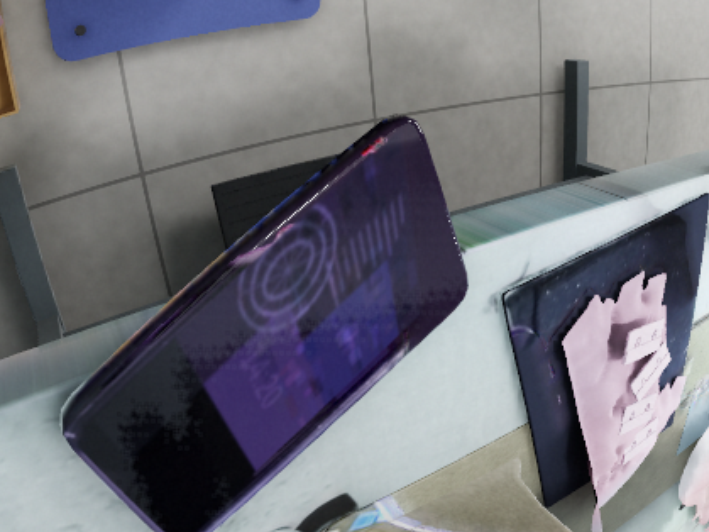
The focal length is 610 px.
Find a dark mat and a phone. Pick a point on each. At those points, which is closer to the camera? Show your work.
Dark mat: at (554, 399), depth: about 31.3 cm
Phone: at (344, 251), depth: about 20.1 cm
Comparison: 20.1 < 31.3
Answer: phone
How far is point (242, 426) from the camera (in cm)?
20.9
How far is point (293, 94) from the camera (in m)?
0.947
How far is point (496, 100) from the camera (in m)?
1.158
